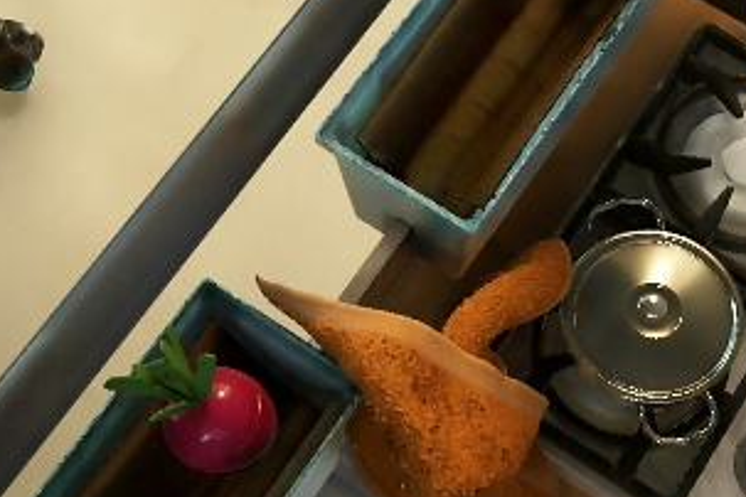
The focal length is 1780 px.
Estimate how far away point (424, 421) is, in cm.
82.9
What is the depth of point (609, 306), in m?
0.97
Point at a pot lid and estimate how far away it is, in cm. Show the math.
Pixel: (629, 298)
Edge pixels: (561, 316), (743, 316)
Size in pixels = 743 − 561 = 182 px
Physical size ≈ 9.9 cm
Distance = focal length × physical size / size in pixels = 1780 × 9.9 / 182 = 96.8 cm
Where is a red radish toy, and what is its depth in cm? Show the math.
Pixel: (203, 434)
Edge pixels: (165, 438), (232, 369)
Size in pixels = √((232 − 165)² + (438 − 369)²) = 96 px
Physical size ≈ 4.5 cm
Distance = focal length × physical size / size in pixels = 1780 × 4.5 / 96 = 83.4 cm
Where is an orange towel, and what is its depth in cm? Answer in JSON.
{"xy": [424, 394], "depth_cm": 83.9}
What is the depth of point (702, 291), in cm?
97.7
